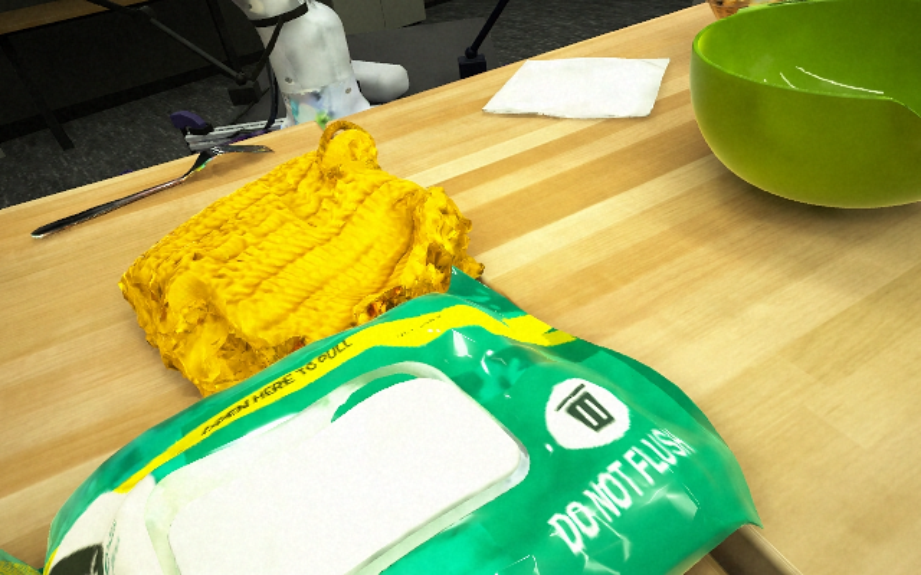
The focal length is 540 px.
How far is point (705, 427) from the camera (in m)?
0.201
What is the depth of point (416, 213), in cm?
30.8
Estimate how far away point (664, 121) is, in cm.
46.4
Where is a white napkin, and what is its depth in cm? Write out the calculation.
Pixel: (619, 92)
Edge pixels: (502, 87), (658, 87)
Span in the image = 658 - 502 = 156 px
Real span ~ 15.5 cm
Depth = focal length * real span / span in the image = 540 * 15.5 / 156 = 53.7 cm
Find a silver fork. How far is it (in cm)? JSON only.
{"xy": [102, 209], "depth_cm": 45.5}
